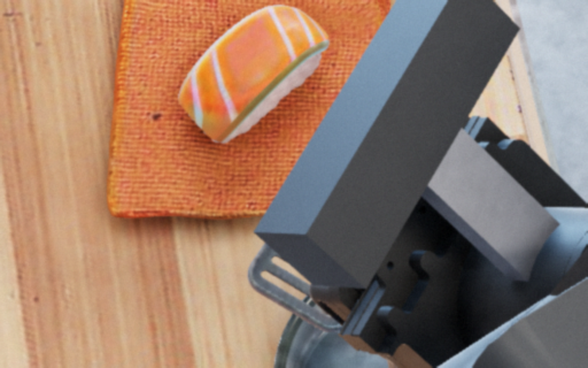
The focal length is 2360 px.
For this image, determine the depth of the spot at pixel column 125, row 1.
[A] 23.2 cm [B] 92.4 cm [C] 46.4 cm
Answer:
B
Determine the distance from the spot at pixel column 125, row 1 to the spot at pixel column 80, row 229.
[A] 4.5 cm [B] 9.5 cm [C] 2.2 cm
Answer:
B
I'm wondering how far the spot at pixel column 551, row 275 is from the spot at pixel column 238, row 225.
[A] 52.0 cm [B] 24.8 cm [C] 108.9 cm
Answer:
B
Tell me the distance between the camera and the spot at pixel column 551, row 275.
[A] 99.0 cm [B] 147.8 cm [C] 66.4 cm
Answer:
C
Between the spot at pixel column 48, row 79 and the spot at pixel column 275, row 288, how far is it?
[A] 16.5 cm [B] 34.6 cm
Answer:
A
Please report the distance between the lens and the spot at pixel column 48, row 79.
[A] 91.9 cm [B] 60.8 cm [C] 26.6 cm [D] 40.2 cm
Answer:
A
How far is the spot at pixel column 275, row 288 from where the picture was taken?
[A] 163.8 cm [B] 80.2 cm
Answer:
B
Give the depth of the spot at pixel column 238, row 225 relative to the camera.
[A] 193.7 cm [B] 41.2 cm [C] 89.4 cm
Answer:
C
